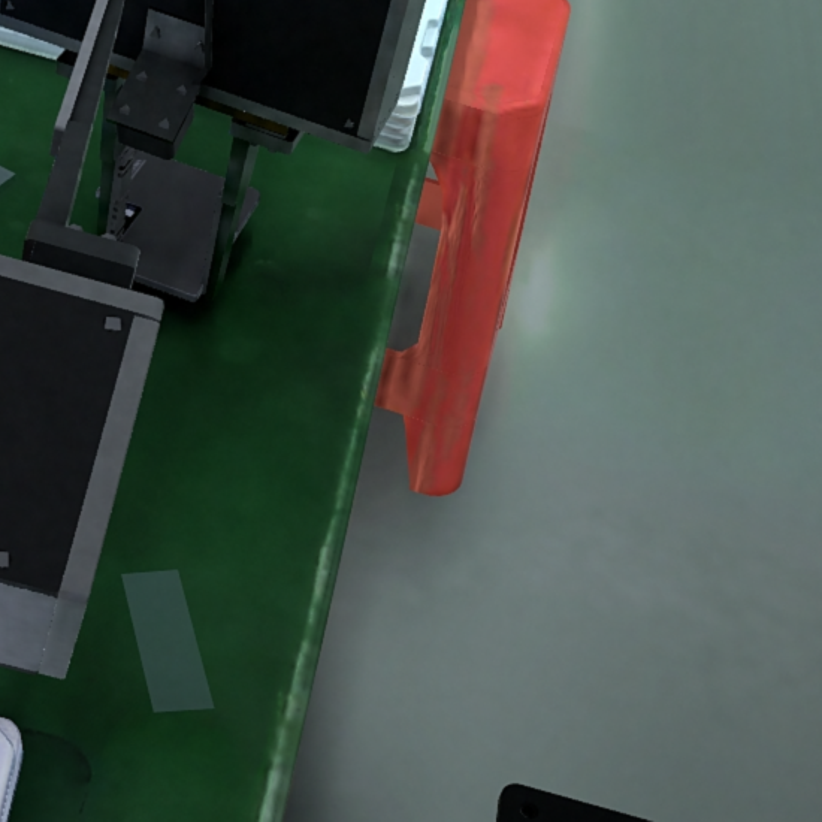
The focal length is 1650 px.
Edge to edge, the clear film strip at (181, 664) spans 2.1 centimetres.
